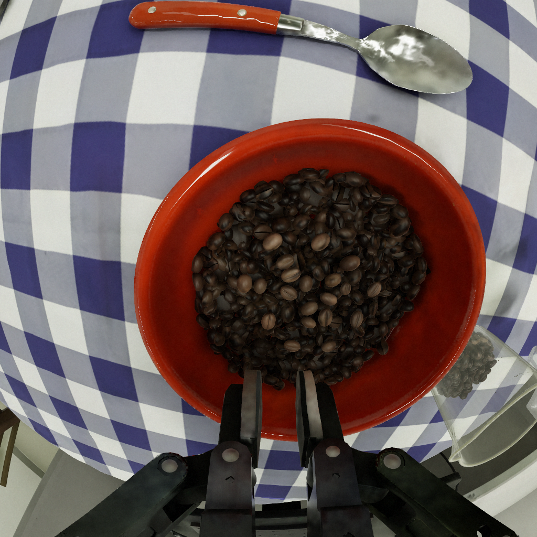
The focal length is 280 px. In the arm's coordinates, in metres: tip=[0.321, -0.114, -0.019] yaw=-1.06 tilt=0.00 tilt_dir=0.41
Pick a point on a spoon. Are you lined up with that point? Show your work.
Spoon: pixel (393, 53)
Where the gripper would land: (275, 332)
Offset right in the image ≈ 0.067 m
Offset up in the image ≈ 0.161 m
Image right, in the arm's axes = (cos(yaw), sin(yaw)) = (cos(-1.06), sin(-1.06)) = (0.489, -0.872)
Image up, in the arm's axes = (-sin(yaw), cos(yaw)) = (0.872, 0.489)
Move = offset right × image right + offset up × image up = 0.067 × (0.489, -0.872) + 0.161 × (0.872, 0.489) = (0.173, 0.020) m
New position = tip + move = (0.321, -0.114) + (0.173, 0.020) = (0.494, -0.094) m
Distance to move = √(0.173² + 0.020²) = 0.174 m
Lined up (within 0.02 m)? 0.174 ≥ 0.02, so no
